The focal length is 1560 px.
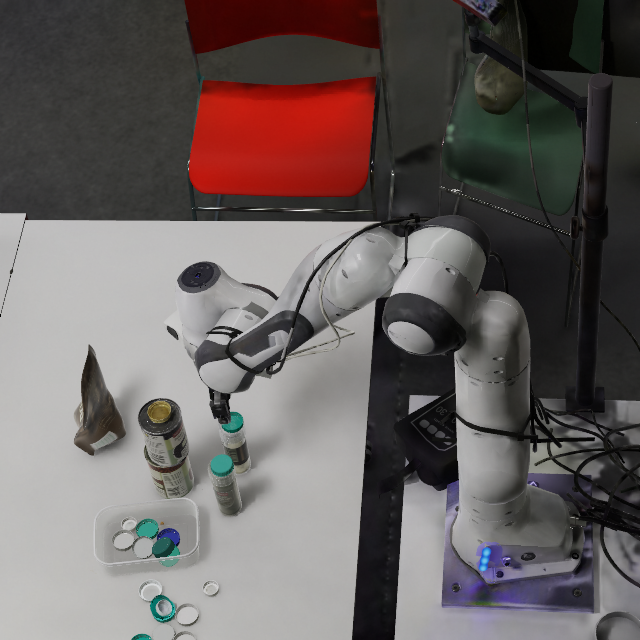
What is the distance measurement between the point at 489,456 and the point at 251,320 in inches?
16.66

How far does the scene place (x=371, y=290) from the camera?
2191 millimetres

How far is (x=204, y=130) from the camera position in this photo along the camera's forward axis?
379.7cm

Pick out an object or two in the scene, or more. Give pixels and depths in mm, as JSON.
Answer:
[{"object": "clear plastic tray", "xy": [182, 511], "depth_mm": 2788}, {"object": "tin can", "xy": [168, 488], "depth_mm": 2788}, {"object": "red chair", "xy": [305, 118], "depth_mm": 3819}, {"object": "dark brown pointed bag", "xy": [95, 394], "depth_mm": 2795}]

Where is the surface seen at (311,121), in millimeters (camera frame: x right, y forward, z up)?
(-21, 3808, 485)

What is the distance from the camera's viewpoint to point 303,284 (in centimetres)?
225.3

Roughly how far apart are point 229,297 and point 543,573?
715 mm

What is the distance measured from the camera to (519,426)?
2.31 metres

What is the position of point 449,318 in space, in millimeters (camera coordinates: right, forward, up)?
(176, 2120, 2)

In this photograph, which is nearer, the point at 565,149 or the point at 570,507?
the point at 570,507

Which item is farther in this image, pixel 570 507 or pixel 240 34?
pixel 240 34

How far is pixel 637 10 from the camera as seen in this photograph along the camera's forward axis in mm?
3583

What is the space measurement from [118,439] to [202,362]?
1.880 ft

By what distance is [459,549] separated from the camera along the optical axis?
2649 millimetres

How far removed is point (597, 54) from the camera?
3.66 metres

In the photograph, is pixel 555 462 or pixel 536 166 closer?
pixel 555 462

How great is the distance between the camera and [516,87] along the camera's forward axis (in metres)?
3.67

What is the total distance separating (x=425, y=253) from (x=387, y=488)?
75.0cm
